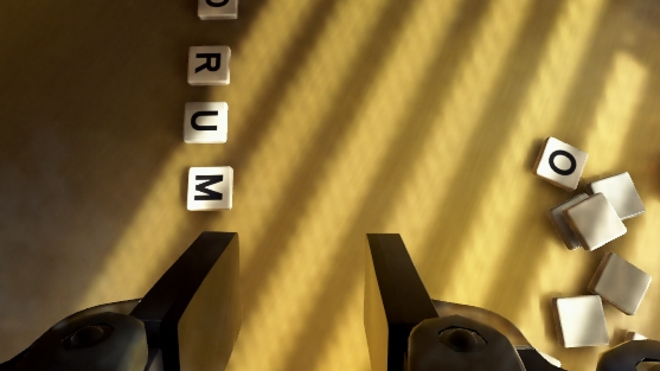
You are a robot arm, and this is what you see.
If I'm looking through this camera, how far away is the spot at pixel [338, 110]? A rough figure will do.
roughly 19 centimetres
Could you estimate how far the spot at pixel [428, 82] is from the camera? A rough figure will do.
roughly 20 centimetres
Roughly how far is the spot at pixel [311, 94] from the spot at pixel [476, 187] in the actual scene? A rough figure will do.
roughly 8 centimetres
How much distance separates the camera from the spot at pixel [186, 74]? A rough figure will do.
roughly 20 centimetres
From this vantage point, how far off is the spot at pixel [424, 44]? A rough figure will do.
roughly 20 centimetres
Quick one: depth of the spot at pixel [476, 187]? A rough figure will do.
roughly 19 centimetres
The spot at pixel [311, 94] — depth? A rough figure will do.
roughly 20 centimetres
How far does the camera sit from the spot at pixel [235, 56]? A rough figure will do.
roughly 20 centimetres
